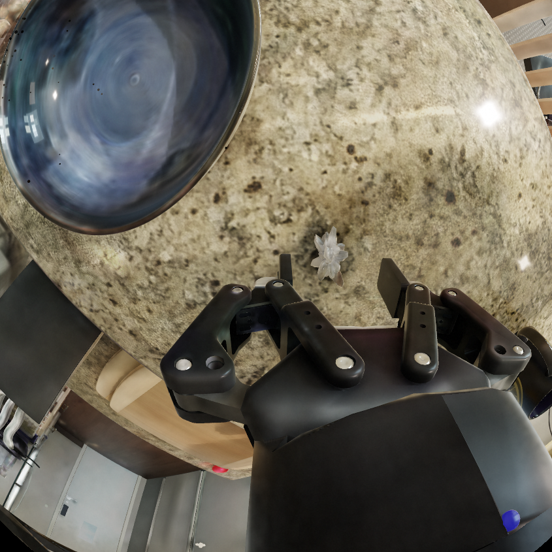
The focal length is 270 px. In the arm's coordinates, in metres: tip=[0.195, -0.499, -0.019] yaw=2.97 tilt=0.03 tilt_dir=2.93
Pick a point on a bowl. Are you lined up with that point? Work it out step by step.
Bowl: pixel (119, 65)
Where the gripper would land: (332, 259)
Error right in the picture ≈ -0.154 m
Error up in the picture ≈ 0.141 m
Picture right, in the arm's axes = (cos(yaw), sin(yaw)) = (cos(2.97), sin(2.97)) = (-0.985, 0.171)
Picture up, in the arm's axes = (-sin(yaw), cos(yaw)) = (-0.171, -0.985)
Move = error right * picture right + error up * picture up = -0.154 * (-0.985, 0.171) + 0.141 * (-0.171, -0.985) = (0.128, -0.165) m
New position = tip + move = (0.195, -0.499) + (0.128, -0.165) = (0.323, -0.664) m
Distance to move = sqrt(0.128^2 + (-0.165)^2) = 0.209 m
Lined up (within 0.02 m)? 0.209 >= 0.02, so no
